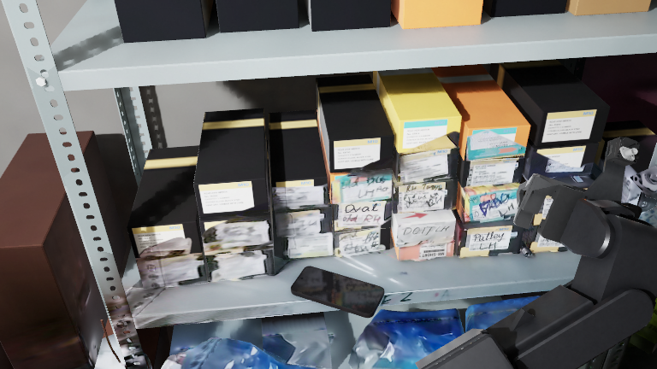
how far between pixel x=466, y=336 and pixel x=547, y=126
[mm]
525 mm.
What's the straight distance from pixel x=329, y=190 over to pixel x=319, y=59, in mm?
334 mm.
Given 1000 mm, is pixel x=319, y=59 nearer the camera than that?
Yes.
Depth to pixel x=130, y=49, please. [mm]
802 mm.
